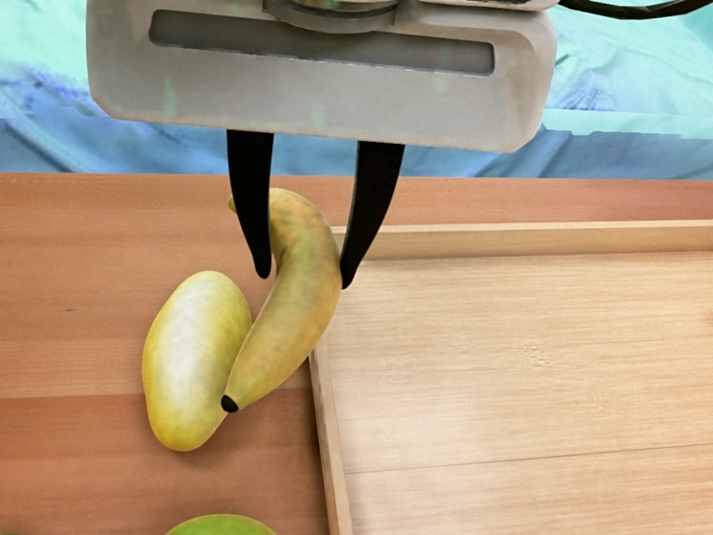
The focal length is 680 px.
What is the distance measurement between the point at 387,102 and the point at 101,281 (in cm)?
29.3

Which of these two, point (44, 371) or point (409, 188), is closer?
point (44, 371)

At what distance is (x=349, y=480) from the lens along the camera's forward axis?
1.313 feet

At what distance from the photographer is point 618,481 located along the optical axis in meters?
0.419

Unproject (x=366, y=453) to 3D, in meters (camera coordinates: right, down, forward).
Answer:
(0.006, 0.112, 0.414)

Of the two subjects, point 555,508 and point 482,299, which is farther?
point 482,299

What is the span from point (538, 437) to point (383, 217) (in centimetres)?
18.5

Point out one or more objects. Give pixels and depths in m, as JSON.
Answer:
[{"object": "yellow mango", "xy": [188, 373], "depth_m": 0.383}, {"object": "yellow banana", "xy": [258, 371], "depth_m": 0.335}]

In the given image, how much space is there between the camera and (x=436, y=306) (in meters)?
0.505

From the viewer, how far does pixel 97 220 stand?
1.779 ft

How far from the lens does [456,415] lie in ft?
1.443

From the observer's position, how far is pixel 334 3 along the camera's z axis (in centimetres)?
25.5

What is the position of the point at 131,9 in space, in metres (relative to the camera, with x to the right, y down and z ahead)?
(-0.088, -0.101, 0.268)

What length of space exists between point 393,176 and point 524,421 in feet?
0.656

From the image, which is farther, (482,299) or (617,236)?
(617,236)

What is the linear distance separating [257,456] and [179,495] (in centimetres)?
4.9

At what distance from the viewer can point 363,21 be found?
26.3 cm

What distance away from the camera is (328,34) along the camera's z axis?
280 millimetres
